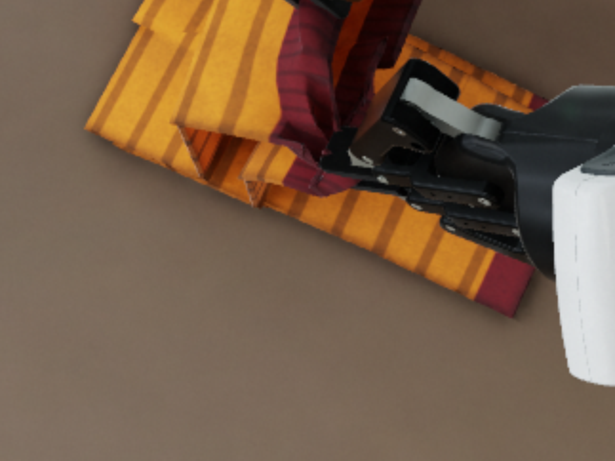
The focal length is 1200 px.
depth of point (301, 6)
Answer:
19.9 inches
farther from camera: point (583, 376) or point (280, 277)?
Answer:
Point (280, 277)
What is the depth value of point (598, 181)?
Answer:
13.1 inches
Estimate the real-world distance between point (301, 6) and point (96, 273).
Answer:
9.7 inches
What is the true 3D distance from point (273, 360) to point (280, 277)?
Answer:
1.9 inches
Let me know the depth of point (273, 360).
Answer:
26.6 inches
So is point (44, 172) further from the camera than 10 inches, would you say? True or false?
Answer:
True
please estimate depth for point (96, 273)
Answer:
27.1 inches
